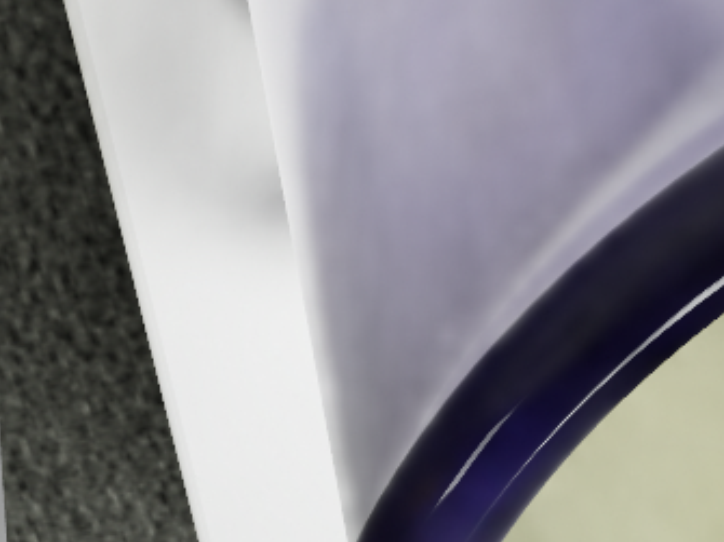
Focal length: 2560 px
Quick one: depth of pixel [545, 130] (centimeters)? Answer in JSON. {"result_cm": 11.8}
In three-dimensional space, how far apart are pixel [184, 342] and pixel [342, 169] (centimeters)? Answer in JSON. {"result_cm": 7.3}
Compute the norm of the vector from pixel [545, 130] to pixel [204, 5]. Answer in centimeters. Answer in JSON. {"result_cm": 7.5}
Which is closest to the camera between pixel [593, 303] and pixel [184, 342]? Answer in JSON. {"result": "pixel [593, 303]"}
